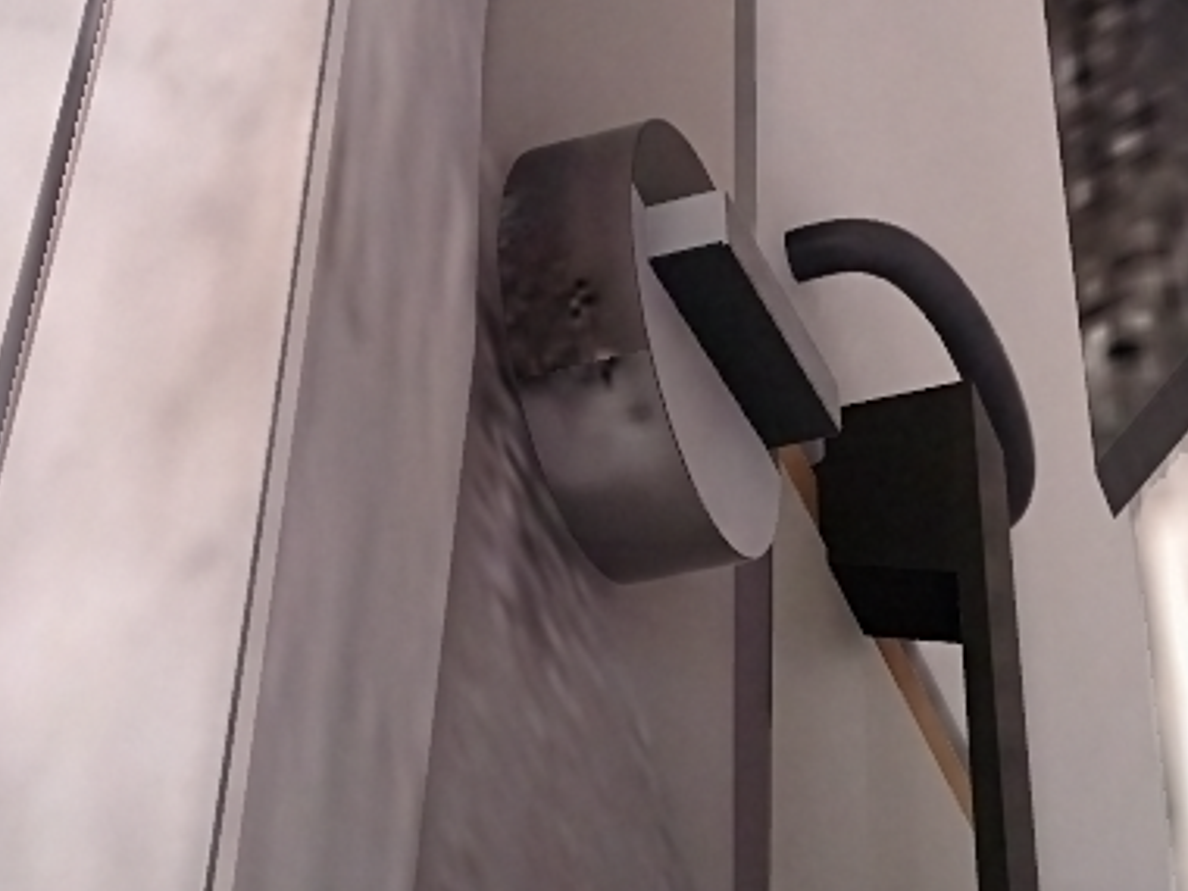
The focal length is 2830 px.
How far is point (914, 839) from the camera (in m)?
0.355
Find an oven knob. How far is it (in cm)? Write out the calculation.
Position in the image: (698, 367)
Edge pixels: (610, 128), (722, 565)
Apparent size = √((722 − 610)² + (565 − 128)²) = 451 px
Physical size ≈ 4.1 cm
Depth = focal length × physical size ÷ apparent size = 2830 × 4.1 ÷ 451 = 25.7 cm
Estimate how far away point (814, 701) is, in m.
0.323
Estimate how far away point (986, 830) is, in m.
0.310
